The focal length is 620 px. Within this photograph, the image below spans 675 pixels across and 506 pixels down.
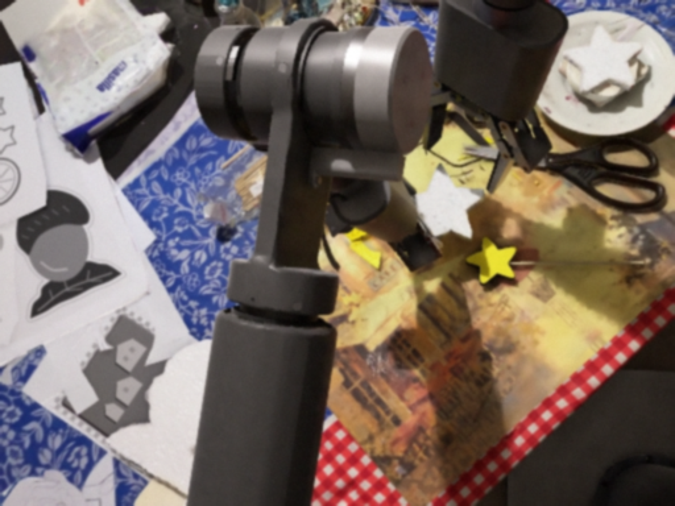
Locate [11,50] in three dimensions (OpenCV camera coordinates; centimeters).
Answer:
(-44.9, -27.9, 86.0)

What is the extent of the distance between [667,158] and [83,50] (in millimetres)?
687

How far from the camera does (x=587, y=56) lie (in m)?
0.66

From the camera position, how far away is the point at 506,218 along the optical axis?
67.1 centimetres

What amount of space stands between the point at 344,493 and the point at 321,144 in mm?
443

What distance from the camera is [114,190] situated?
769mm

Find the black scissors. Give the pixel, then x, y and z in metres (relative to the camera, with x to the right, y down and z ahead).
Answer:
(618, 171), at (0.296, -0.085, 0.656)

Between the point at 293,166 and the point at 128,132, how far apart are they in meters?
0.58

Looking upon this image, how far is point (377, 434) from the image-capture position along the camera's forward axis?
636 millimetres

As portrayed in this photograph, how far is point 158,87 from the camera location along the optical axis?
0.78m

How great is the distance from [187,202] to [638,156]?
0.51 metres

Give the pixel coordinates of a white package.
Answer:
(108,70)

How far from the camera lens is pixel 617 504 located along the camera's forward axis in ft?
3.65

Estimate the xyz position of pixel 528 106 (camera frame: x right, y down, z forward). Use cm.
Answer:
(14.3, -11.0, 46.7)

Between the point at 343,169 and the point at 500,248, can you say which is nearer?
the point at 343,169

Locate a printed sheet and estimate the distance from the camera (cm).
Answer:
(73, 285), 74.2 cm

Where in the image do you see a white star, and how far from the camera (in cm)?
(607, 58), 65.1 cm

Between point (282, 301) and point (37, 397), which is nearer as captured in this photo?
point (282, 301)

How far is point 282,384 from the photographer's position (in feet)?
0.89

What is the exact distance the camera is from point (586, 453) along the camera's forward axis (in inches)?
48.93

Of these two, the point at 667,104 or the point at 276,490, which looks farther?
the point at 667,104
